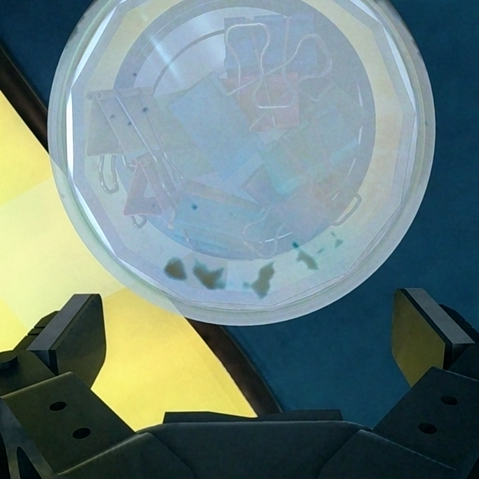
> For the fingers to point straight at pixel 449,211, how much horizontal and vertical travel is needed?
right 83 mm, up 19 mm
> Quick one: lateral offset from the jaws to pixel 73,26?
left 64 mm
> how far to pixel 39,65 from the fingertips
124 mm
> Teleop question: on the wrist feed, do I drive up or down to aim at pixel 73,26?
up
> Estimate depth: pixel 73,26.
187 mm
> Suppose you drive the end effector forward by 40 mm. Would you still come up short of pixel 449,211? (yes/no)
yes
